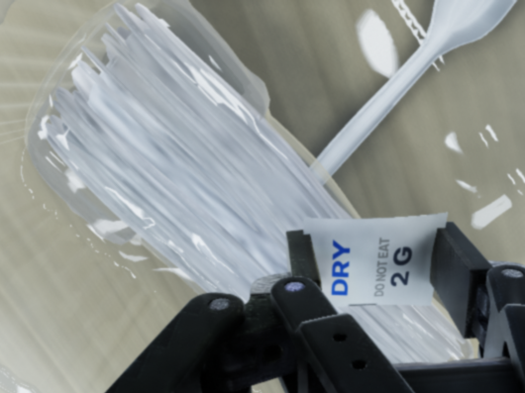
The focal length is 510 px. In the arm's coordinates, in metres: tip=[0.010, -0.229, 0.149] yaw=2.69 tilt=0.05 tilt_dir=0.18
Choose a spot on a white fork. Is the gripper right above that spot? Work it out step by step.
White fork: at (468, 19)
Where the gripper would land: (349, 189)
Offset right in the picture ≈ 0.045 m
Offset up in the picture ≈ 0.070 m
Picture right, in the arm's axes = (cos(yaw), sin(yaw)) = (cos(2.69), sin(2.69)) = (-0.900, 0.436)
Picture up, in the arm's axes = (-sin(yaw), cos(yaw)) = (-0.436, -0.900)
Move = offset right · picture right + offset up · picture up = 0.045 · (-0.900, 0.436) + 0.070 · (-0.436, -0.900) = (-0.071, -0.043) m
Goal = tip + move = (0.010, -0.229) + (-0.071, -0.043) = (-0.061, -0.272) m
Distance to move = √((-0.071)² + (-0.043)²) = 0.083 m
Lined up (within 0.02 m)? 0.083 ≥ 0.02, so no
